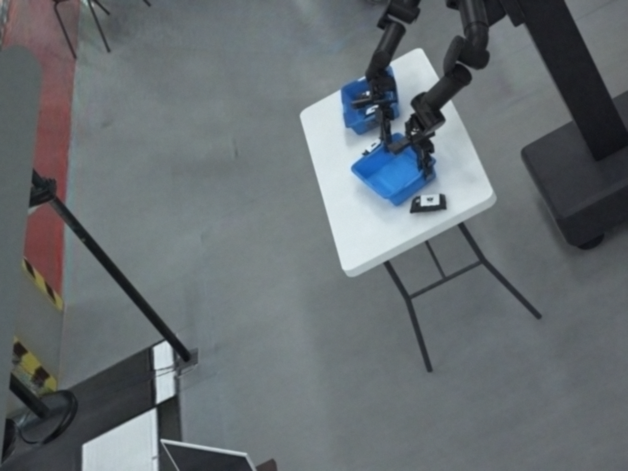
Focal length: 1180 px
Q: distance camera the black packet at pixel (431, 200)
A: That's 13.7 ft.
Q: From the camera's point of view, how much farther is the point at (196, 371) than the point at (580, 444)?
A: The point at (196, 371) is farther by 4.5 ft.
Q: How far from the black packet at pixel (431, 200) is the point at (361, 288)?
A: They're about 4.0 ft apart.
